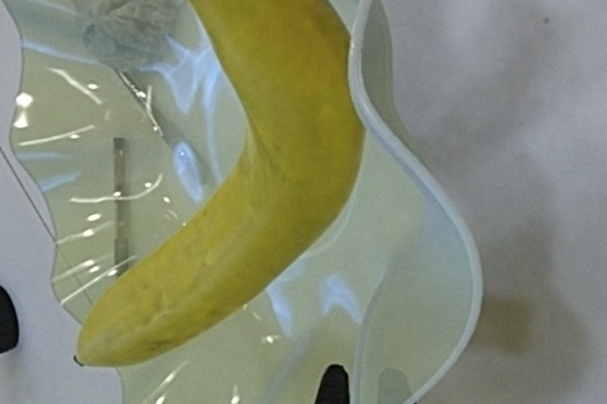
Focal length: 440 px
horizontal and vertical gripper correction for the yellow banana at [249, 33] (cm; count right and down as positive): -2.4, -8.9
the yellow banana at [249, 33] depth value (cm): 9.2
